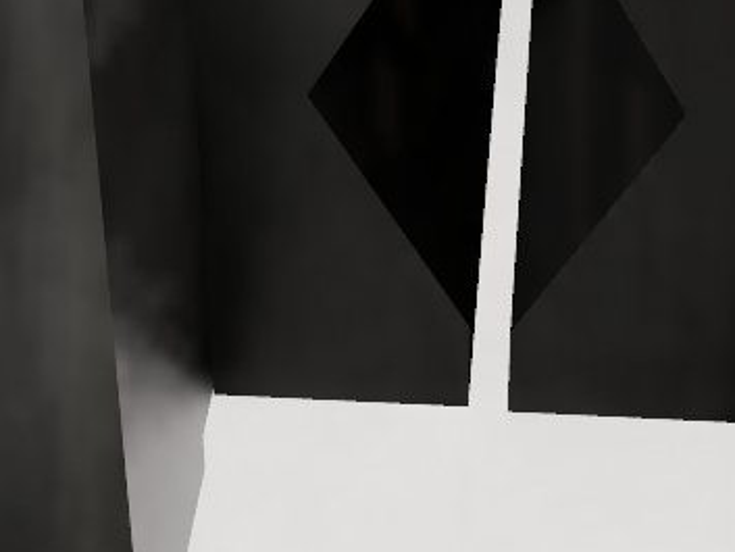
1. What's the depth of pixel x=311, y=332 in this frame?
2.7 inches
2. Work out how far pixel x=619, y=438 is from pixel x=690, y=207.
3.7 inches
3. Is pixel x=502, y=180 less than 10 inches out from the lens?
Yep
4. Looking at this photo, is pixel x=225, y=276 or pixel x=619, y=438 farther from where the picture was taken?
Pixel x=619, y=438
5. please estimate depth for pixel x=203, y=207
2.6 inches
